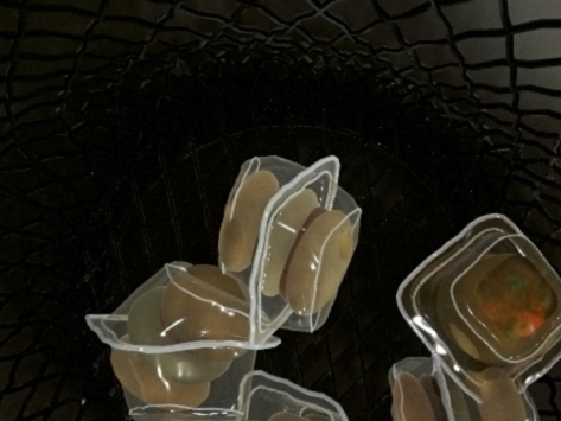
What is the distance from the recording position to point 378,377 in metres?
0.200

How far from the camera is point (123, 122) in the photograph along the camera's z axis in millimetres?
184

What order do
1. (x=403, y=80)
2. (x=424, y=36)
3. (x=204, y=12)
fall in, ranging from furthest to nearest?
(x=424, y=36), (x=403, y=80), (x=204, y=12)

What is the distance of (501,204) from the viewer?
0.600 ft

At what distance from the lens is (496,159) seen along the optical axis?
7.21 inches

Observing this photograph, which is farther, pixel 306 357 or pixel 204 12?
pixel 306 357

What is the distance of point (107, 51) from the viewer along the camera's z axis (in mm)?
180

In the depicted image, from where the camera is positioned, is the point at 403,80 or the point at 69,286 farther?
the point at 69,286

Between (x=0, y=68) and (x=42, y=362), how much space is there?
82 millimetres

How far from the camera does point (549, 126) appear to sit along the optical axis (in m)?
0.181

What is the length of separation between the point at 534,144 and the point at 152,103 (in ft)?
0.302

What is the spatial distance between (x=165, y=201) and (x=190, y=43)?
0.063m

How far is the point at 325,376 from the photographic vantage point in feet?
0.640

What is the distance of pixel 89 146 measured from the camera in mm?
181

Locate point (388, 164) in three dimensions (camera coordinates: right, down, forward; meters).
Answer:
(0.027, -0.012, 0.180)

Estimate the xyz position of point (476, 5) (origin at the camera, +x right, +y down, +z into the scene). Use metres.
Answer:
(0.048, -0.050, 0.174)
